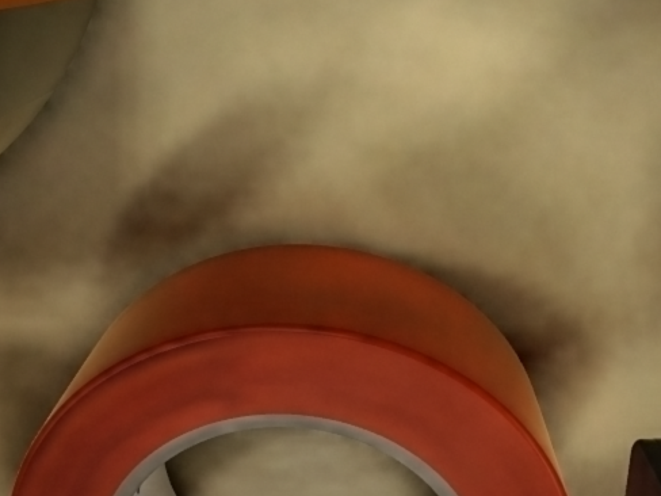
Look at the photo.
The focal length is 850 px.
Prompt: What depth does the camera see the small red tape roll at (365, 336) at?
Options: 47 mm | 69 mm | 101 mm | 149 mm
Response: 69 mm

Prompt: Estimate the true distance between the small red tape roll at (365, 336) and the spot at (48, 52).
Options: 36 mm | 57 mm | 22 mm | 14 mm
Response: 36 mm

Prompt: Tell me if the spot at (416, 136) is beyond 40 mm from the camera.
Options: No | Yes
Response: Yes

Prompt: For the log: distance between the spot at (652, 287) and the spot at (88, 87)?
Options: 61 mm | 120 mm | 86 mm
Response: 61 mm

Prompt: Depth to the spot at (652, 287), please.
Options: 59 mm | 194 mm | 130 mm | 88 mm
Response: 88 mm

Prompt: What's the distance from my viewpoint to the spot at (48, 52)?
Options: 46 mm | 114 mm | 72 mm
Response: 72 mm

